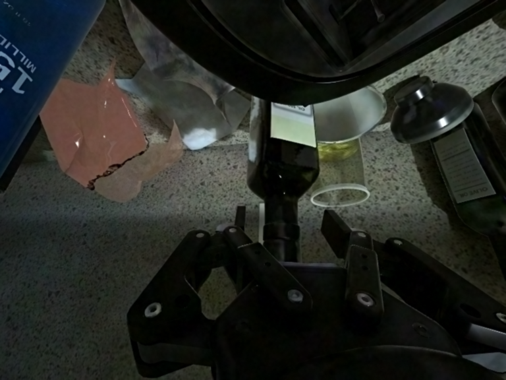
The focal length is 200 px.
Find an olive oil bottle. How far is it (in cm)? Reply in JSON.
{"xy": [278, 146], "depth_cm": 15.6}
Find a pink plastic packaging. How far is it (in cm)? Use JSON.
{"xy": [115, 154], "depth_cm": 31.4}
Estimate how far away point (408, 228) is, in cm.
32.1
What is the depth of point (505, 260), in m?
0.25
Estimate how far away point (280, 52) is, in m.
0.08
